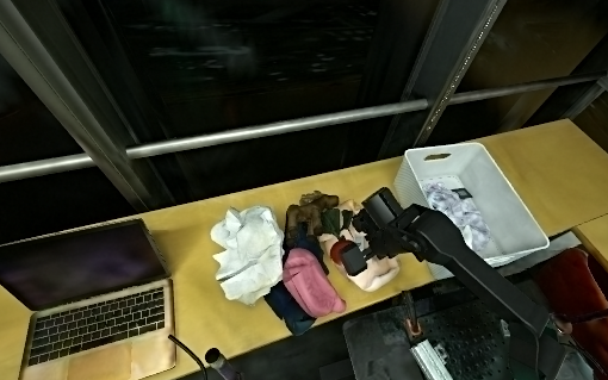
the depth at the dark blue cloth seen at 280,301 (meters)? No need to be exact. 0.72
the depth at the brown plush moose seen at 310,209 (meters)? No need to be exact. 0.85
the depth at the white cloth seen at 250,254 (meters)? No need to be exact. 0.74
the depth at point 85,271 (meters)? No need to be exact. 0.70
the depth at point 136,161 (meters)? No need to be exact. 0.85
